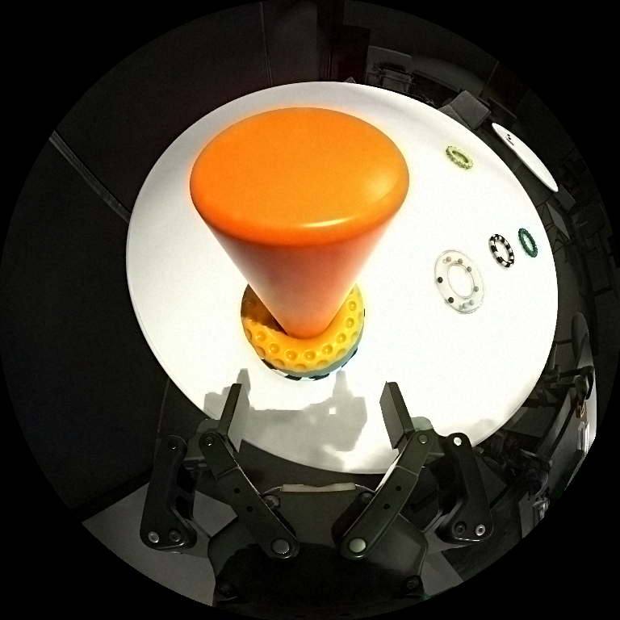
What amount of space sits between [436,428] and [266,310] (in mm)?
223

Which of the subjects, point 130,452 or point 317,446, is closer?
point 317,446

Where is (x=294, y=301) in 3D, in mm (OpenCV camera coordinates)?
(-4, -2, 53)

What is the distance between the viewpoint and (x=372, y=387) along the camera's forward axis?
0.662ft

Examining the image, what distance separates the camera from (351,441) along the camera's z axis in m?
0.188

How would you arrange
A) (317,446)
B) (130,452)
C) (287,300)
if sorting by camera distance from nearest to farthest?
(287,300), (317,446), (130,452)

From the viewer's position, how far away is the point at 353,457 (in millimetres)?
184

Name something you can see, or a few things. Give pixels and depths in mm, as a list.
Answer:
- orange ring stacker post (303, 164): 27 mm
- transparent ring (455, 258): 215 mm

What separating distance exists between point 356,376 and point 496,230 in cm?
35.2

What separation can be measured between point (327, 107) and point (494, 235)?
1.409 ft

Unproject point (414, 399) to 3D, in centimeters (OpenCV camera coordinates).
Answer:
(11.2, 9.5, 19.8)

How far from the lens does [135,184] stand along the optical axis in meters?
0.568

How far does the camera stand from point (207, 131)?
1.013ft

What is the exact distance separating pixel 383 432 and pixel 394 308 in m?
0.133

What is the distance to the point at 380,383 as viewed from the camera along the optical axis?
7.99 inches

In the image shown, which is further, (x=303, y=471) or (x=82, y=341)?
(x=303, y=471)

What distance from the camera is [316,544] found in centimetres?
4.3

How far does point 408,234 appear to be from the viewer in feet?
0.804
